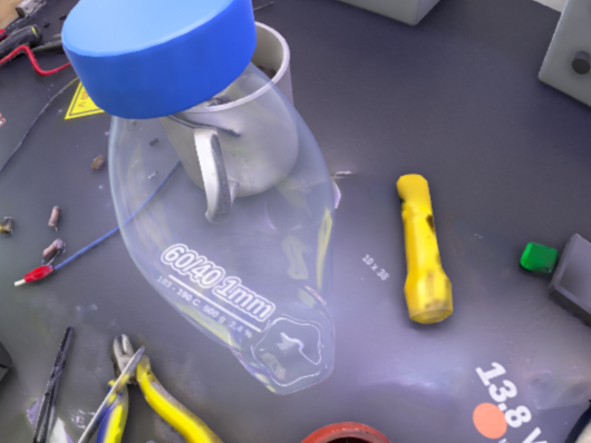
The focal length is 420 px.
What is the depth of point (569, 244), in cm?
25.2
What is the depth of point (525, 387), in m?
0.214
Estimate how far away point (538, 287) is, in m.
0.248
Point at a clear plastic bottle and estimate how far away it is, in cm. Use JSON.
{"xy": [224, 209], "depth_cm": 6.7}
